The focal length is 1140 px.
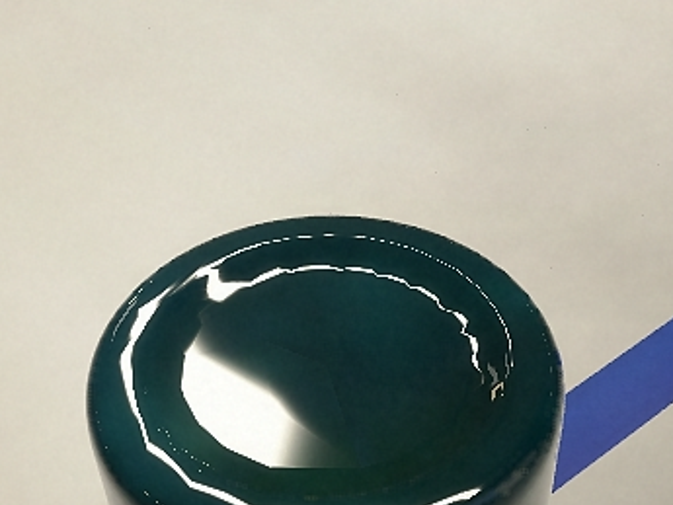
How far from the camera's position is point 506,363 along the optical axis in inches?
8.93

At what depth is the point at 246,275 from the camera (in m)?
0.253

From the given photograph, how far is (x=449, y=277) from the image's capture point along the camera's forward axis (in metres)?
0.247

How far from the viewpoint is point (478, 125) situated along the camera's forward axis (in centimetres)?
45.5

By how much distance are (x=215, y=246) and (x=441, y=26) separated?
0.286m

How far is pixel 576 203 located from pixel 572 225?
0.041ft

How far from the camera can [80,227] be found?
1.360ft

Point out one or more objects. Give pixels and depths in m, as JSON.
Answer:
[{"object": "dark teal mug", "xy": [285, 500], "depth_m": 0.203}]

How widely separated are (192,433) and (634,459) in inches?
6.17

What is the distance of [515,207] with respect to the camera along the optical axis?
414 mm

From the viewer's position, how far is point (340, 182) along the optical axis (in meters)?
0.430

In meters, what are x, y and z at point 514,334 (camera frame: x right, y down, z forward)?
(0.036, 0.017, 0.232)

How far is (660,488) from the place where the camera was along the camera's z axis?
12.42 inches

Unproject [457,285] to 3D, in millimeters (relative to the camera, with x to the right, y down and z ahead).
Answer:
(26, 7, 246)
